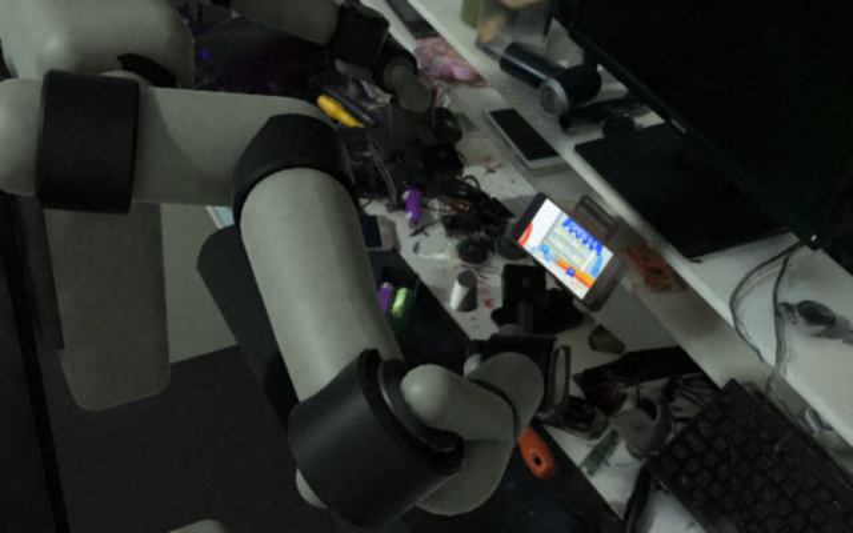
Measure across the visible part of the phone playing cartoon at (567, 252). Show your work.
True span ≈ 7.7 cm
Endpoints: (549, 274), (588, 227)
Span in the image = √((588 - 549)² + (274 - 227)²) = 61 px
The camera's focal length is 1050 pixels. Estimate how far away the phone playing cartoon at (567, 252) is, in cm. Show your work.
Distance from the camera = focal length · true span / span in the image = 1050 · 7.7 / 61 = 132.5 cm
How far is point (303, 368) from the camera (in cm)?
61.4
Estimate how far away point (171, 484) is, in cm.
199.8
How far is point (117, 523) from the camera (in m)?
1.92
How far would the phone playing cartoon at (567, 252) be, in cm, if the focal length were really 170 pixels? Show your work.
Distance from the camera = focal length · true span / span in the image = 170 · 7.7 / 61 = 21.5 cm
